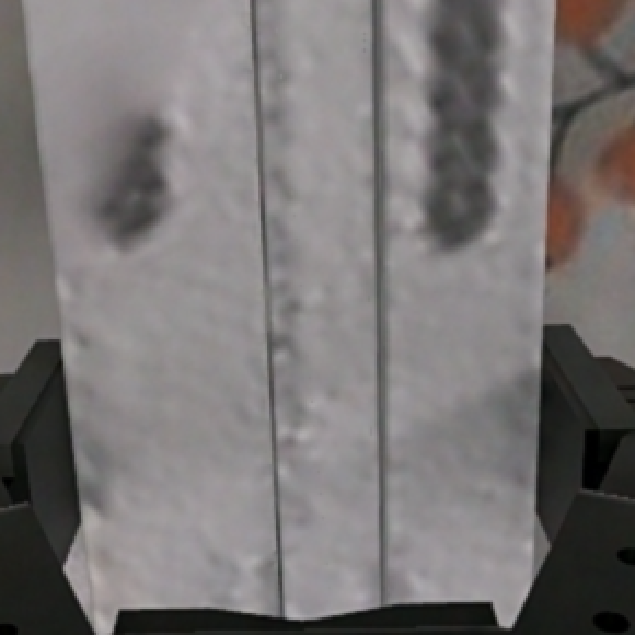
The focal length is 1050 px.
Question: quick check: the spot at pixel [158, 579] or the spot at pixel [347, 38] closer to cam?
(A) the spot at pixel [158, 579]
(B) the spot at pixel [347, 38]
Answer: B

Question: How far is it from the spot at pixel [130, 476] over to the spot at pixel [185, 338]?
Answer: 0.8 inches

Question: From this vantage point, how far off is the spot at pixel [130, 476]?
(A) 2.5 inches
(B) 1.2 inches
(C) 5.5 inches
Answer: C

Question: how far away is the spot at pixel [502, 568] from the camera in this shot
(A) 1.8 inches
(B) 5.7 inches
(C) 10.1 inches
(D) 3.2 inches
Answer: B

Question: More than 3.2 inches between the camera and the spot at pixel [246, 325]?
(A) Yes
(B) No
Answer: A

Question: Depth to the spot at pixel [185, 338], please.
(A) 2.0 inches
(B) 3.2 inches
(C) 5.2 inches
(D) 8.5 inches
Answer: C

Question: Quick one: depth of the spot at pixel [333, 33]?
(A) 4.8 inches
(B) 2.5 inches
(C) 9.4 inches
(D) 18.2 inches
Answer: A

